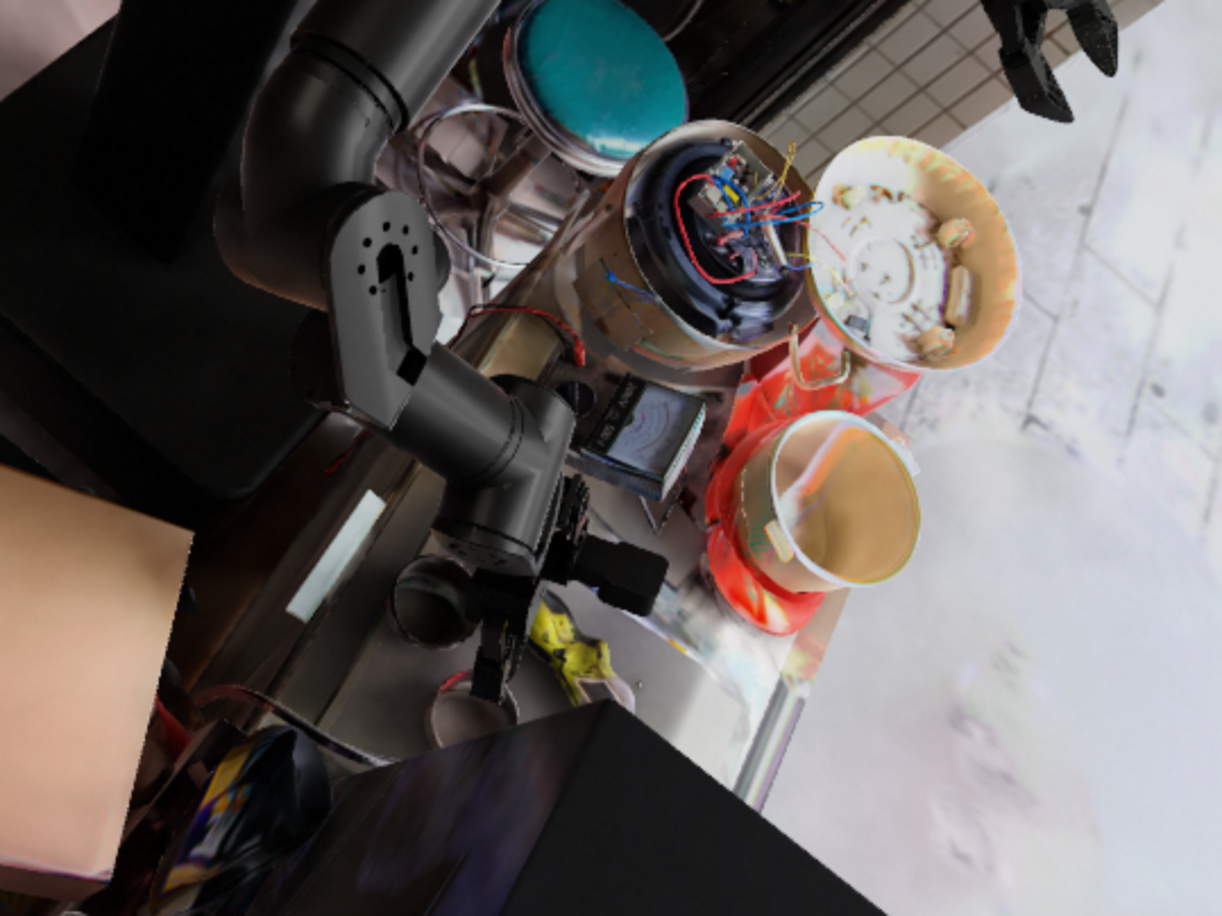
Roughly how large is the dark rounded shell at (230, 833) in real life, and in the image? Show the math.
Real size: about 17.9 cm
Edges: (149, 914), (317, 747)
Size in pixels = sqrt((317 - 149)^2 + (914 - 747)^2) = 237 px
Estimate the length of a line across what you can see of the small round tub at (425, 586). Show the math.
Real size: about 9.1 cm
Edges: (433, 553), (433, 650)
Size in pixels = 650 - 553 = 97 px
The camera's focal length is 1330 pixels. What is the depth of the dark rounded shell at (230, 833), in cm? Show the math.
Distance from the camera = focal length * real size / size in pixels = 1330 * 17.9 / 237 = 100.5 cm
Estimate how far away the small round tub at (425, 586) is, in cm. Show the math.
Distance from the camera = focal length * real size / size in pixels = 1330 * 9.1 / 97 = 124.8 cm
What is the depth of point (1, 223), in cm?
175.1
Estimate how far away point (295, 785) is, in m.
1.059
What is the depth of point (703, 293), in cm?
132.6
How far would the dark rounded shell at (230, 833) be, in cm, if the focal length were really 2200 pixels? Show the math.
Distance from the camera = focal length * real size / size in pixels = 2200 * 17.9 / 237 = 166.2 cm
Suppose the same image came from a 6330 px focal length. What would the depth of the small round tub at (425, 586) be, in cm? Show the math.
Distance from the camera = focal length * real size / size in pixels = 6330 * 9.1 / 97 = 593.8 cm
